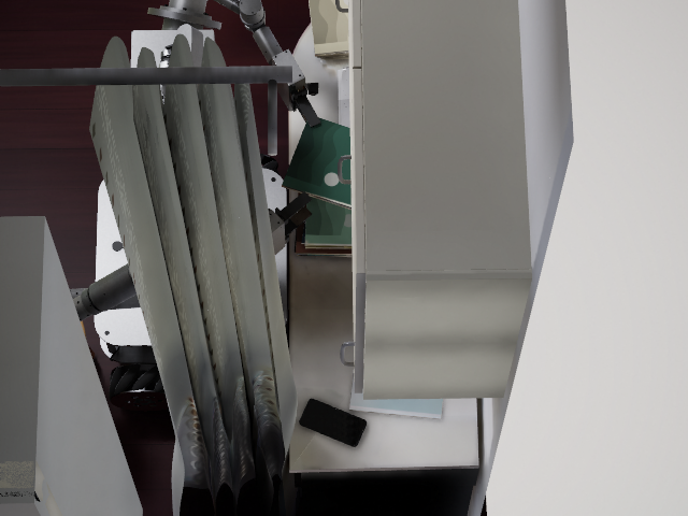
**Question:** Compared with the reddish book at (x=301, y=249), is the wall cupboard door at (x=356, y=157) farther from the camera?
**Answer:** No

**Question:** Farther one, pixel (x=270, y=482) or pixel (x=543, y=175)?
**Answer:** Pixel (x=270, y=482) sits farther back.

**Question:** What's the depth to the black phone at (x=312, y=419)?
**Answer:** About 16.7 ft from the camera.

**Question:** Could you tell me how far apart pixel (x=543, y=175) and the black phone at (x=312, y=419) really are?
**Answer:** They're about 5.1 ft apart.

